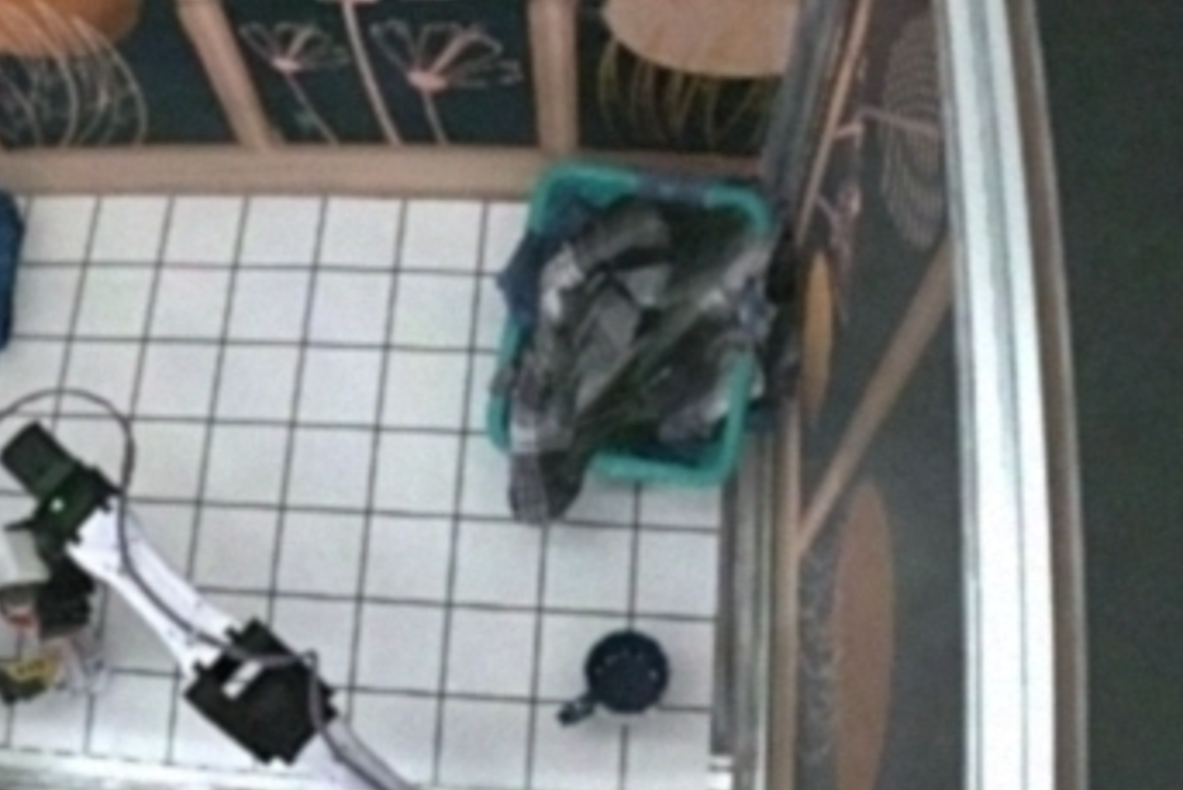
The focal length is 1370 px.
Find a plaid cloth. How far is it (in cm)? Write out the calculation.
Location: (619, 374)
Endpoints: (514, 396), (796, 255)
Size in the image = √((796 − 514)² + (396 − 255)²) = 315 px
Real size ≈ 35.0 cm
Distance = focal length × real size / size in the image = 1370 × 35.0 / 315 = 152.2 cm
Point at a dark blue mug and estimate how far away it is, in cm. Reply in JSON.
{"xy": [636, 681], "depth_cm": 145.8}
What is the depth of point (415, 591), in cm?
149.1
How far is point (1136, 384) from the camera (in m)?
2.39
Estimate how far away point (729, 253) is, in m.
1.46
